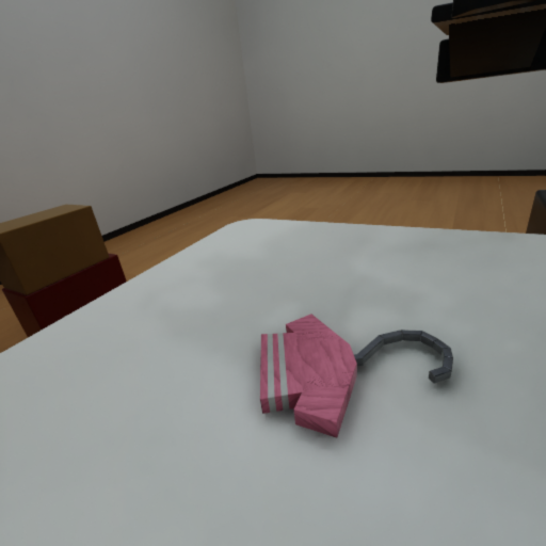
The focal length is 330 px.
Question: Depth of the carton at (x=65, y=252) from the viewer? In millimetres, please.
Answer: 1370

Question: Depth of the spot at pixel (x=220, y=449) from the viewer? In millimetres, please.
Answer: 115

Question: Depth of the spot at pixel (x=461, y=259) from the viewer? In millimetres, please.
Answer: 222

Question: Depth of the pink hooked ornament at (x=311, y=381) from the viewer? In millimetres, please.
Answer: 127

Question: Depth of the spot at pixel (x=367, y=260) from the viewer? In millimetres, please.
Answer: 236

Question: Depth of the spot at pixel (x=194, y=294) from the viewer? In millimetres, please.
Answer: 218

